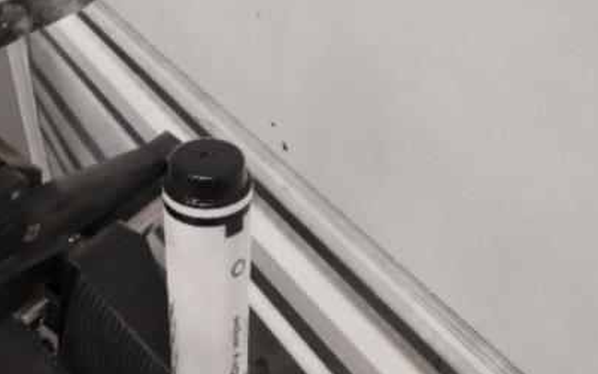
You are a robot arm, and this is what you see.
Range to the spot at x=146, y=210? ~239 millimeters
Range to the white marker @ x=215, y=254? ~137 millimeters
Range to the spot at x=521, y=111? ~223 millimeters
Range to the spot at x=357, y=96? ~292 millimeters
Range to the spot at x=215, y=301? ~144 millimeters
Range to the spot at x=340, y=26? ~288 millimeters
